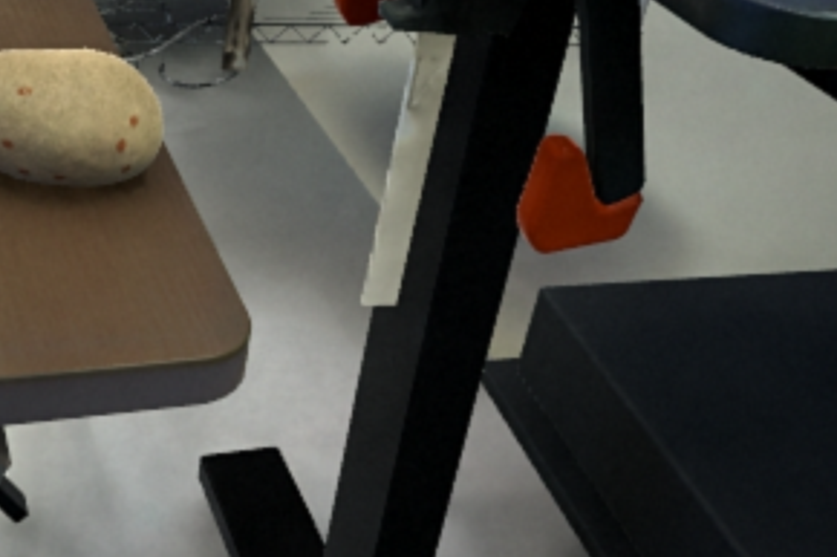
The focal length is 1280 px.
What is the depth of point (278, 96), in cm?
209.2
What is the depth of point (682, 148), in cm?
212.8
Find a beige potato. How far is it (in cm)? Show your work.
Location: (62, 134)
Edges: (57, 49), (57, 183)
Size in the image = 183 - 49 = 134 px
Actual size ≈ 3.9 cm
Distance = focal length · actual size / size in the image = 1280 · 3.9 / 134 = 37.3 cm
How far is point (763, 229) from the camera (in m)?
1.921
